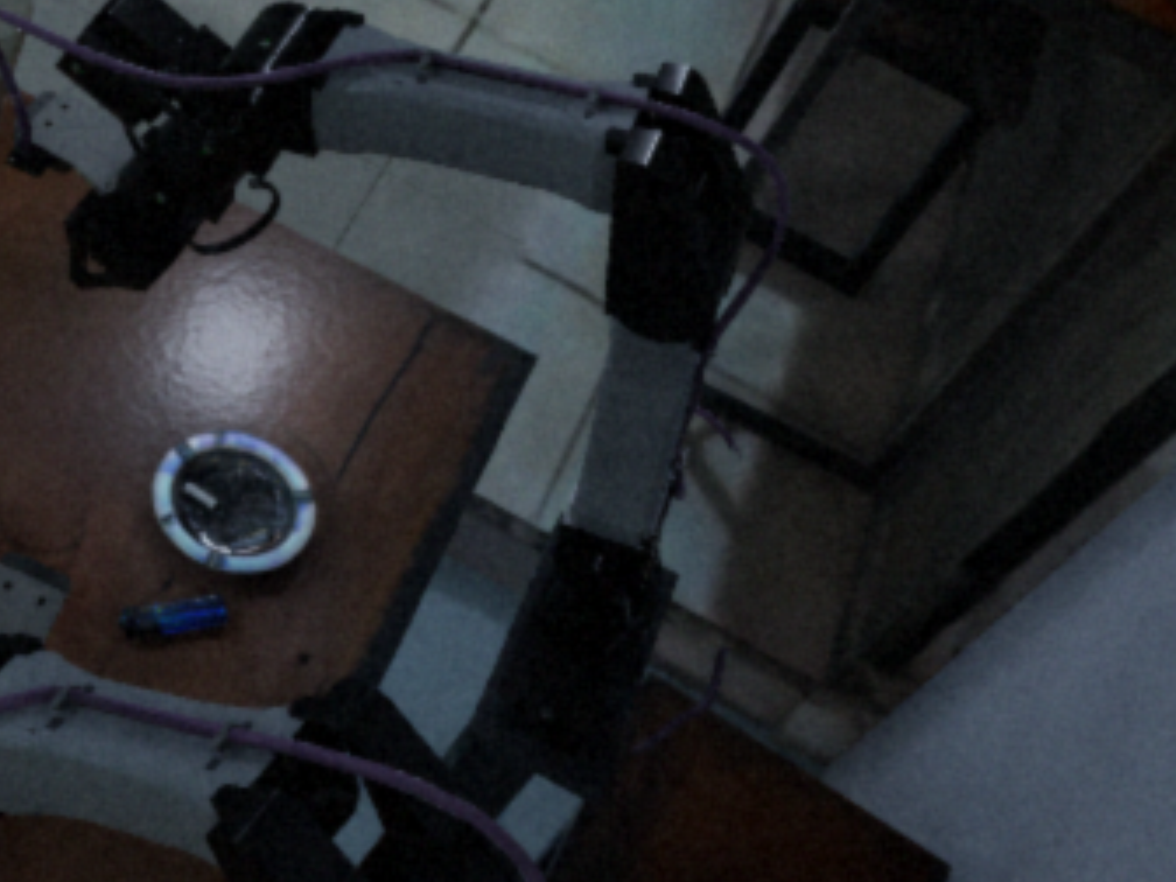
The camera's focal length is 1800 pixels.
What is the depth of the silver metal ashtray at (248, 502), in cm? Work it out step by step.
True size ≈ 11.7 cm
Opposite edges: (154, 502), (315, 502)
Size in the image = 315 - 154 = 161 px
Distance from the camera = focal length × true size / size in the image = 1800 × 11.7 / 161 = 130.8 cm
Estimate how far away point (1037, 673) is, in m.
1.77
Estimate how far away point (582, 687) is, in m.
1.27
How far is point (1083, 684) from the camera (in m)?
1.66
